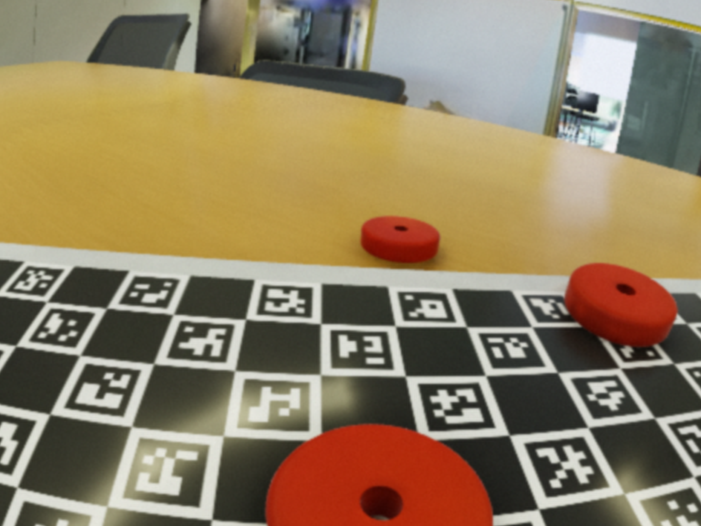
<question>If you stretched a string from point (22, 253) straight to the red disc at (426, 491), how long would it be (inches)? A rough figure will do. Spell it out.</question>
<answer>six inches</answer>
<question>Which has the larger distance to the camera, the red disc at (426, 491) or point (282, 251)?</question>
<answer>point (282, 251)</answer>
<question>Quick one: depth of point (29, 341) (inches)? A rough figure will do. Spell it out.</question>
<answer>four inches</answer>
<question>Point (282, 251) and point (423, 487): distance (inches)? A rough figure will do. Spell it out.</question>
<answer>six inches</answer>
<question>Find the distance between point (366, 483) and the camera. Give it in inches. A rough figure will do. Spell it out.</question>
<answer>three inches</answer>
<question>In this picture, how far from the camera is point (244, 373) (inches)? A rough figure will do. Spell it out.</question>
<answer>four inches</answer>
<question>Which of point (103, 185) and point (423, 487) is at the greater distance from the camera?</question>
<answer>point (103, 185)</answer>
